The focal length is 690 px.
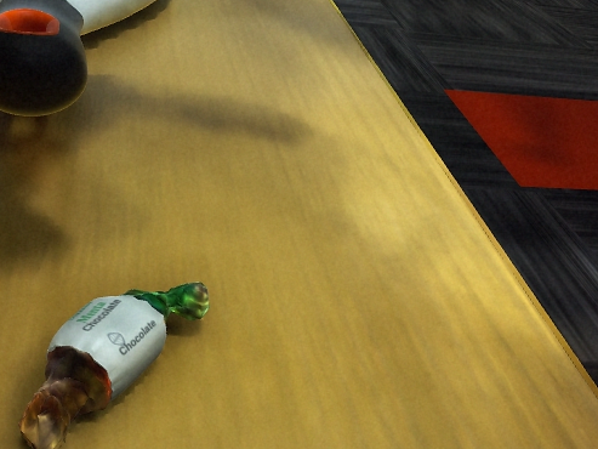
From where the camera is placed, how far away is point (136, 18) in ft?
1.187

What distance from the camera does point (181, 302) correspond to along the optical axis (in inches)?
6.60

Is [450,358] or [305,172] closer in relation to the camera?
[450,358]

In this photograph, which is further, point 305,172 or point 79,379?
point 305,172

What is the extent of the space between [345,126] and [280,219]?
0.270 ft

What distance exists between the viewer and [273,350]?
17.9 centimetres

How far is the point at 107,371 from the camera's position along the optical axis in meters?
0.145

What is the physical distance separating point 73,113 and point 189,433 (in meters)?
0.157

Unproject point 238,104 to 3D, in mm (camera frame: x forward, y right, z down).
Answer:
(297, -26, -51)

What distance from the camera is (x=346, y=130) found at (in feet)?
0.967

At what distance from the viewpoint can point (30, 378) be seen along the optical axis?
0.158 m

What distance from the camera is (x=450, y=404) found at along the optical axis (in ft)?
0.573

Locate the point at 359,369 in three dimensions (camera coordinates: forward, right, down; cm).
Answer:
(17.9, 1.6, 3.8)

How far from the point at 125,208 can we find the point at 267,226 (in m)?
0.046

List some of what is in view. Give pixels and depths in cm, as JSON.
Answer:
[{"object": "candy", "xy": [91, 336], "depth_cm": 14.6}]

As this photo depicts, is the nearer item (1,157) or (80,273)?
(80,273)

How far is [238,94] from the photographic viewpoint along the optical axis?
1.005 ft

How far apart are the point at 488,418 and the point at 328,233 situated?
80mm
